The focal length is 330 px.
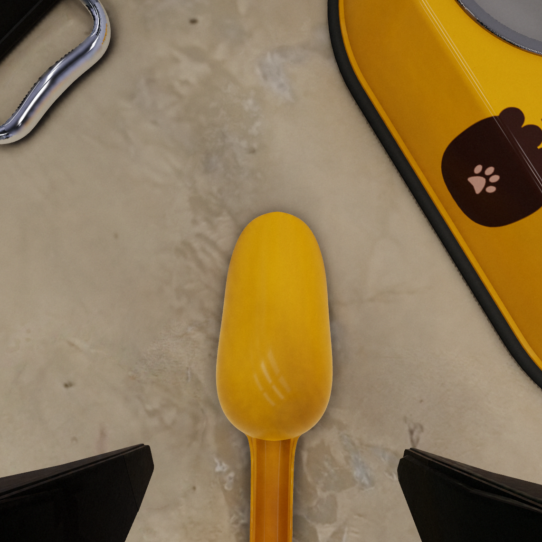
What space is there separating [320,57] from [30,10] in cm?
16.9

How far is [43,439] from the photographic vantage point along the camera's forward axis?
0.184m

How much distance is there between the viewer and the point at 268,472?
0.175 meters

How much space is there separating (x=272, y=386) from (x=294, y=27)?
8.11 inches

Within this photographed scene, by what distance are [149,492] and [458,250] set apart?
8.51 inches

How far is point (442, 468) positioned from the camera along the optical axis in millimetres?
84

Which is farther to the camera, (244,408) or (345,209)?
(345,209)

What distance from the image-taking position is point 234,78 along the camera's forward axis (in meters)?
0.201

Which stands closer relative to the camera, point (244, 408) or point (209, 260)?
point (244, 408)

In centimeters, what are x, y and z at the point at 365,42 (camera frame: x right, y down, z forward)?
(5.2, -12.5, 18.4)

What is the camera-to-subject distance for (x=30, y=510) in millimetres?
60

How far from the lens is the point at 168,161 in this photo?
197 mm

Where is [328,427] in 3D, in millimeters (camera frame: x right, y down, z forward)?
(32, 87, 180)

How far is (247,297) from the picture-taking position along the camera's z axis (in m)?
0.161

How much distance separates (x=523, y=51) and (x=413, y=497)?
7.49 inches

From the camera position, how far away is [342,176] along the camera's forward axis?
0.194 m

